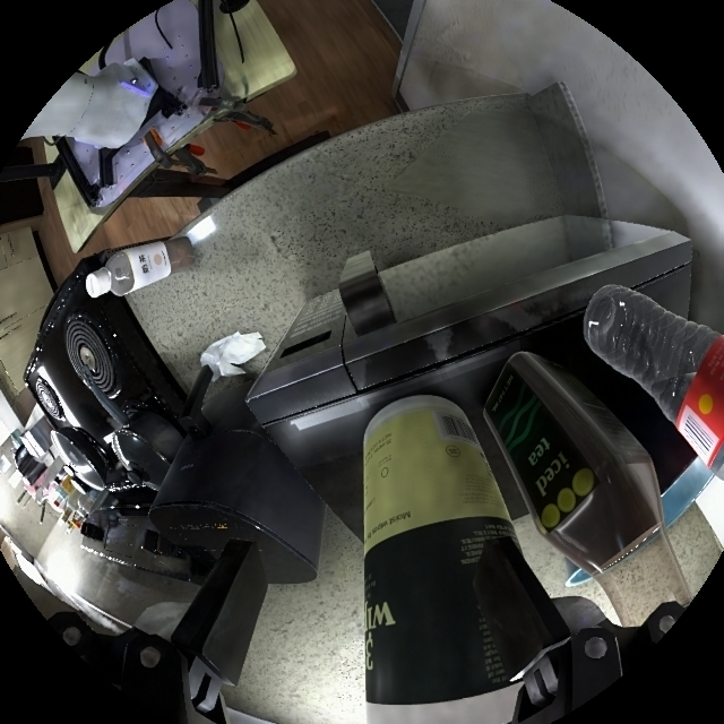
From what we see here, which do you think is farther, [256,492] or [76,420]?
[76,420]

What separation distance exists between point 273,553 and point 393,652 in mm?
324

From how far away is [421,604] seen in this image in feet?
0.251

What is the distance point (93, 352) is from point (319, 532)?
2.021ft

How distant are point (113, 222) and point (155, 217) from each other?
0.365 m

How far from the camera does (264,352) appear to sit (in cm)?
49.8

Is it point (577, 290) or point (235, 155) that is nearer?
point (577, 290)

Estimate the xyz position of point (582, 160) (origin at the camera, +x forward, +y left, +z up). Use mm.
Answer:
(248, -328, 301)

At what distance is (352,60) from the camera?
2.451 ft

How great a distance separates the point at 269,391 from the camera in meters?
0.204

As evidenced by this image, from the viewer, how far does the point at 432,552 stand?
9.5cm

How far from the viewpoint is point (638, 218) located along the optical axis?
0.698 feet

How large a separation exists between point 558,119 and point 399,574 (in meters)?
0.560

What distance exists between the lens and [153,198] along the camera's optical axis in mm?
1018

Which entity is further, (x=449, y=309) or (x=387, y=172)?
(x=387, y=172)

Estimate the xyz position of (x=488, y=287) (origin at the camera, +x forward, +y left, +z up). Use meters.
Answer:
(0.189, -0.093, 0.055)

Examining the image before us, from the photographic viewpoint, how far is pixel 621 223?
0.681 ft

